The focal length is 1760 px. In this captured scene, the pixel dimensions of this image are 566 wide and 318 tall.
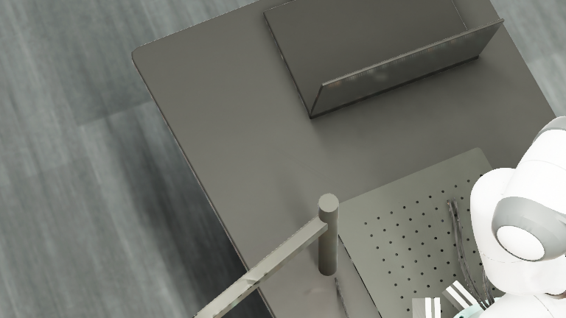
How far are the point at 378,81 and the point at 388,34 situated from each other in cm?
17.7

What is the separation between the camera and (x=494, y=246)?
2.466 m

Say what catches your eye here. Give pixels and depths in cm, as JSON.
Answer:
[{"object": "laptop", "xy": [326, 70], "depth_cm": 325.6}]

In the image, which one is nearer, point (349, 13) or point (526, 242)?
point (526, 242)

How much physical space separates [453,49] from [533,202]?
843mm

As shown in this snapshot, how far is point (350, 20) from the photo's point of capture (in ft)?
10.825

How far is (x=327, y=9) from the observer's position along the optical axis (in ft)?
10.864

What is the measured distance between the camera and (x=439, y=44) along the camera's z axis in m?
3.023

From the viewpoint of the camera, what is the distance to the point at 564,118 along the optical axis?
2.401 metres

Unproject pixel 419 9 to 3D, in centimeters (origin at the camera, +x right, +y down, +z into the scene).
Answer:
(25.6, -28.0, 330.7)

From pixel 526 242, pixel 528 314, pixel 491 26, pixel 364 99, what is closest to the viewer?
pixel 526 242

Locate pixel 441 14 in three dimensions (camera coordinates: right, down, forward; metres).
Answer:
(0.296, -0.271, 3.302)

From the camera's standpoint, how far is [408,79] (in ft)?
10.591

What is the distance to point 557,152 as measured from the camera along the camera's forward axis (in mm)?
2355

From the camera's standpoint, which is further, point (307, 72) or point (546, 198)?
point (307, 72)

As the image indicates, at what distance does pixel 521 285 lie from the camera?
2.515 m

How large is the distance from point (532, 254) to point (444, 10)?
105.6cm

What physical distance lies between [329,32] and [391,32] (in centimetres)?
11.5
